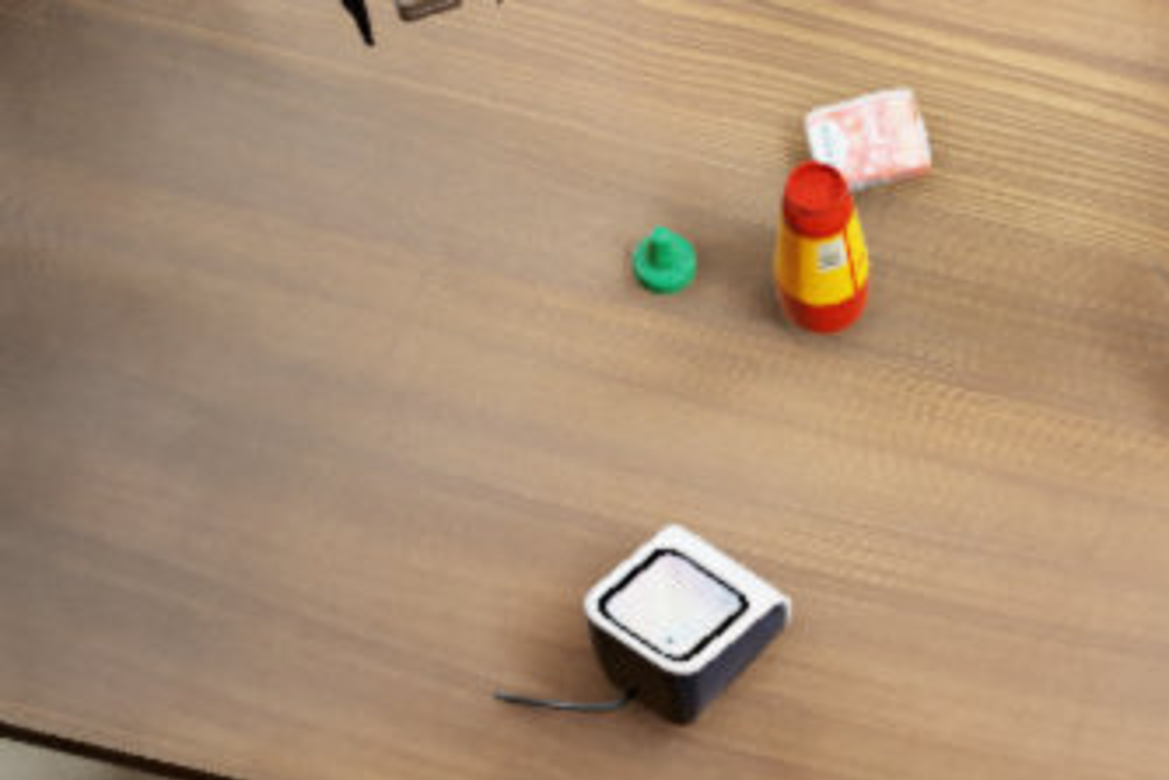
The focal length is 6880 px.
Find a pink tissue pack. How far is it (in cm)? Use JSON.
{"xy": [841, 138], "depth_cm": 450.9}
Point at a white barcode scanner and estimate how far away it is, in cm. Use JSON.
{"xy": [680, 659], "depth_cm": 427.2}
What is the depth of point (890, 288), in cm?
449.5
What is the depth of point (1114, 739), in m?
4.346
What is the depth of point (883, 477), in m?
4.432
